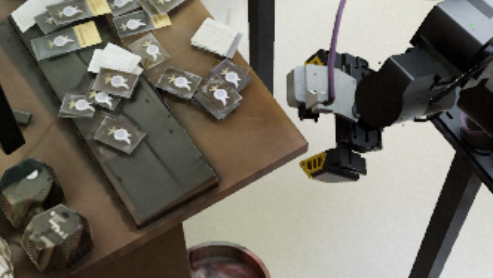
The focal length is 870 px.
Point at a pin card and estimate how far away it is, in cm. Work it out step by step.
Location: (60, 15)
Opposite edges: (50, 15), (106, 1)
Apparent size = sqrt((106 - 50)**2 + (15 - 1)**2) = 58 px
Real size ~ 8.6 cm
Depth = focal length * real size / apparent size = 870 * 8.6 / 58 = 129.0 cm
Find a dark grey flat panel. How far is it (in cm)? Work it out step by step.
Location: (164, 164)
Opposite edges: (105, 176), (182, 127)
Apparent size = sqrt((182 - 105)**2 + (176 - 127)**2) = 91 px
Real size ~ 12.8 cm
Depth = focal length * real size / apparent size = 870 * 12.8 / 91 = 122.4 cm
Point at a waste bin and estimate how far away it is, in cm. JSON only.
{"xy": [221, 268], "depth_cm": 164.9}
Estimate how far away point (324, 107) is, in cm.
90.5
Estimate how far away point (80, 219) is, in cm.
111.7
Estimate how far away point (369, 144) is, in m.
0.985
